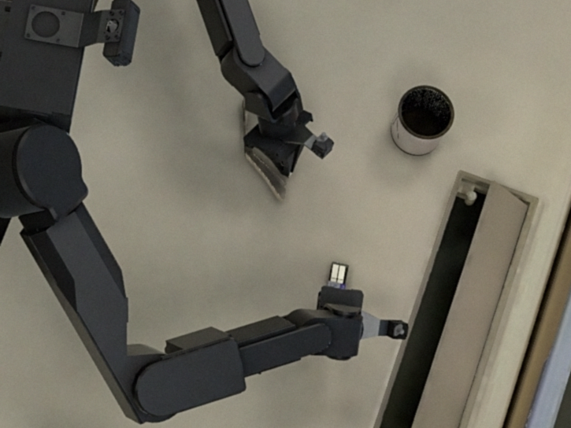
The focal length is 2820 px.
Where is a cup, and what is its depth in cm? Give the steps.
Location: (424, 121)
Edge pixels: (397, 111), (448, 130)
Apparent size = √((448 − 397)² + (130 − 111)²) = 54 px
Physical size ≈ 8.6 cm
Depth = focal length × physical size / apparent size = 2820 × 8.6 / 54 = 449.1 cm
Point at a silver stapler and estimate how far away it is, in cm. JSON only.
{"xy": [278, 188], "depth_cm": 446.7}
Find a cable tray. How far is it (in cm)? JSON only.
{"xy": [469, 327], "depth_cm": 442.4}
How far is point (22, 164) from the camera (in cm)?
388.5
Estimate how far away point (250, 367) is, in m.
4.09
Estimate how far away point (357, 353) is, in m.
4.19
